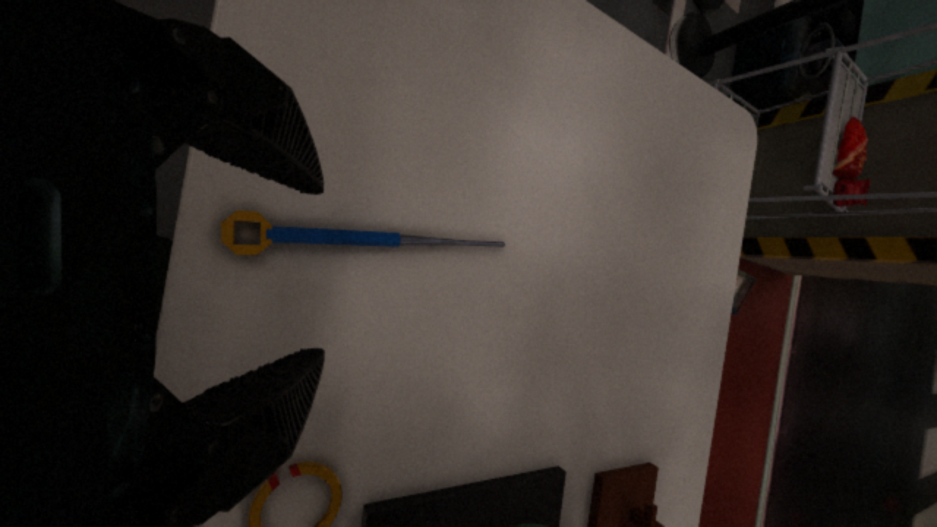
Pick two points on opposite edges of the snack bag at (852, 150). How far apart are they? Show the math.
Real size ≈ 22.5 cm
Endpoints: (845, 179), (860, 121)
Size in the image = sqrt((860 - 845)^2 + (179 - 121)^2) = 60 px
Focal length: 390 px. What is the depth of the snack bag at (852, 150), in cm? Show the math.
Depth = focal length * real size / size in the image = 390 * 22.5 / 60 = 146.2 cm
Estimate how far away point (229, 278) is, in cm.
23.3
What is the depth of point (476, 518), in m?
0.32
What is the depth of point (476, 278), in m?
0.32
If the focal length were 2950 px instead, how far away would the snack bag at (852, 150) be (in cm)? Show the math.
Depth = focal length * real size / size in the image = 2950 * 22.5 / 60 = 1106.2 cm
